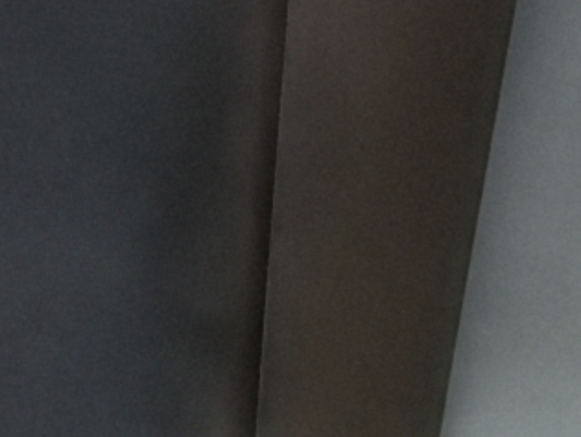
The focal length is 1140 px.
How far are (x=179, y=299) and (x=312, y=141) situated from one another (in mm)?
31

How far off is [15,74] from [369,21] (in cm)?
4.2

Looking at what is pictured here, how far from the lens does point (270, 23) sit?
0.418ft

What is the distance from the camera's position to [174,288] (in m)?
0.147

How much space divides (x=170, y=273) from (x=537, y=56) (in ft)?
0.176

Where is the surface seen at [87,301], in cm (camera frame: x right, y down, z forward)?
(-2.6, 1.1, 14.8)

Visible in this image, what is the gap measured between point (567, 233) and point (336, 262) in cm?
3.6

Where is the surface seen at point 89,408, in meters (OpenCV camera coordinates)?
(-0.027, 0.026, 0.158)

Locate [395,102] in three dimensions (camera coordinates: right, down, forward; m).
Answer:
(0.012, -0.013, 0.127)

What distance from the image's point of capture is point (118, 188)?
0.139m

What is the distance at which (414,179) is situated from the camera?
13.2 cm

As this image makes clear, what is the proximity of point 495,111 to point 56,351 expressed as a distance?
67 millimetres

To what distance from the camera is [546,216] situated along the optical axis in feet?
0.504

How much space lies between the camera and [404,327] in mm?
143

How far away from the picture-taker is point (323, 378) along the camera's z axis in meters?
0.148

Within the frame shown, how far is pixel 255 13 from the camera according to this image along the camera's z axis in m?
0.127

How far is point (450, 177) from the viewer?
13.2cm
